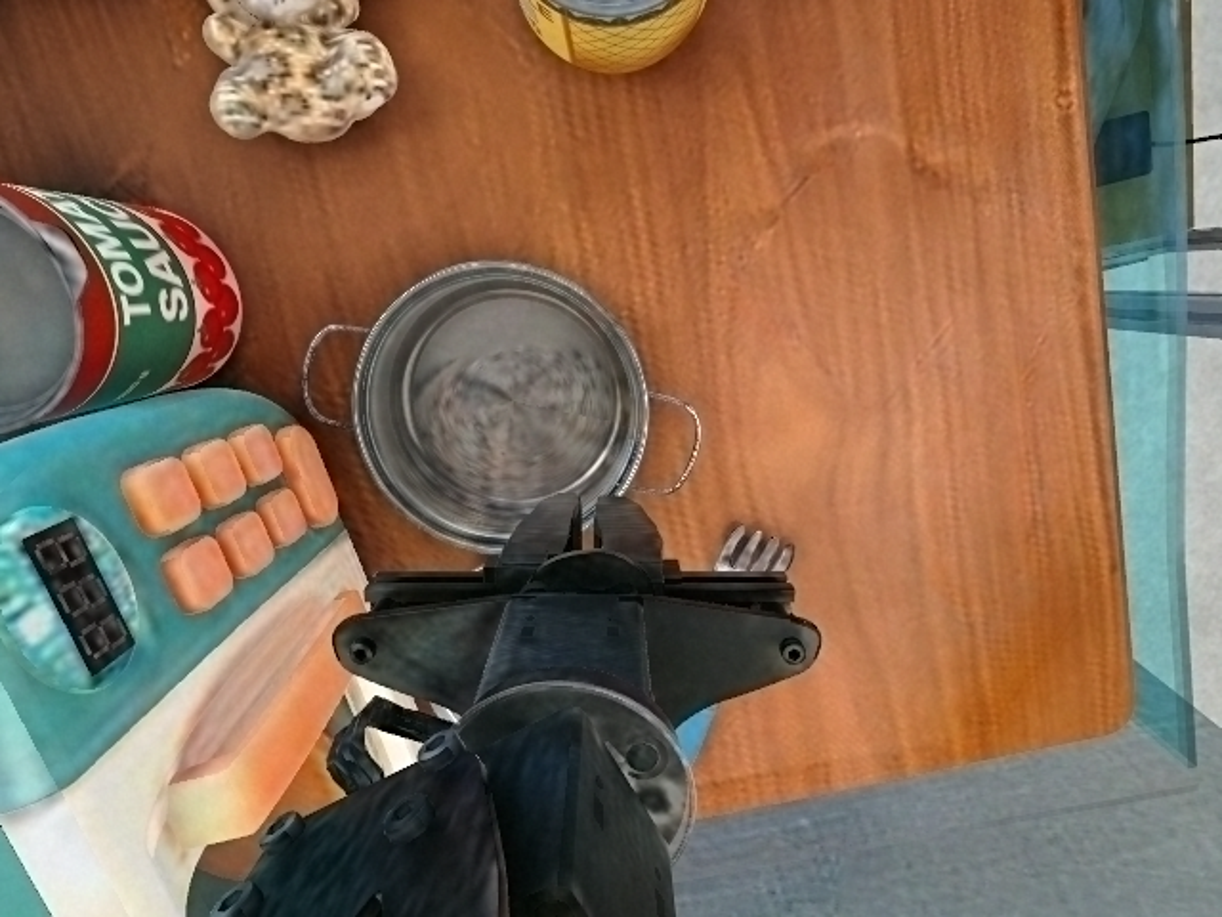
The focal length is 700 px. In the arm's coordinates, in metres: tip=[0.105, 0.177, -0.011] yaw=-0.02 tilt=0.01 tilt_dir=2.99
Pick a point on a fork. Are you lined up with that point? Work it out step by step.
Fork: at (745, 553)
Spot straight below the gripper: (595, 480)
Offset right in the picture ≈ 0.059 m
Offset up in the picture ≈ -0.029 m
Picture right, in the arm's axes = (cos(yaw), sin(yaw)) = (cos(-0.02), sin(-0.02)) = (1.000, -0.020)
Picture up, in the arm's axes = (-sin(yaw), cos(yaw)) = (0.020, 1.000)
Move = offset right × picture right + offset up × picture up = 0.059 × (1.000, -0.020) + (-0.029) × (0.020, 1.000) = (0.058, -0.030) m
New position = tip + move = (0.105, 0.177) + (0.058, -0.030) = (0.163, 0.147) m
Length of the move = √(0.058² + (-0.030)²) = 0.065 m
Lined up (within 0.02 m)? 0.065 ≥ 0.02, so no
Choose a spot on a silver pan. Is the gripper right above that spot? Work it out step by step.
Silver pan: at (476, 428)
Spot straight below the gripper: (595, 480)
Offset right in the picture ≈ -0.045 m
Offset up in the picture ≈ 0.019 m
Picture right, in the arm's axes = (cos(yaw), sin(yaw)) = (cos(-0.02), sin(-0.02)) = (1.000, -0.020)
Picture up, in the arm's axes = (-sin(yaw), cos(yaw)) = (0.020, 1.000)
Move = offset right × picture right + offset up × picture up = -0.045 × (1.000, -0.020) + 0.019 × (0.020, 1.000) = (-0.045, 0.020) m
New position = tip + move = (0.105, 0.177) + (-0.045, 0.020) = (0.060, 0.197) m
Length of the move = √((-0.045)² + 0.020²) = 0.049 m
Lined up (within 0.02 m)? 0.049 ≥ 0.02, so no
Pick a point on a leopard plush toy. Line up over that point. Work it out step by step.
Leopard plush toy: at (321, 85)
Spot straight below the gripper: (595, 480)
Offset right in the picture ≈ -0.084 m
Offset up in the picture ≈ 0.131 m
Picture right, in the arm's axes = (cos(yaw), sin(yaw)) = (cos(-0.02), sin(-0.02)) = (1.000, -0.020)
Picture up, in the arm's axes = (-sin(yaw), cos(yaw)) = (0.020, 1.000)
Move = offset right × picture right + offset up × picture up = -0.084 × (1.000, -0.020) + 0.131 × (0.020, 1.000) = (-0.081, 0.133) m
New position = tip + move = (0.105, 0.177) + (-0.081, 0.133) = (0.024, 0.310) m
Length of the move = √((-0.081)² + 0.133²) = 0.156 m
Lined up to begin with (within 0.02 m)? 0.156 ≥ 0.02, so no
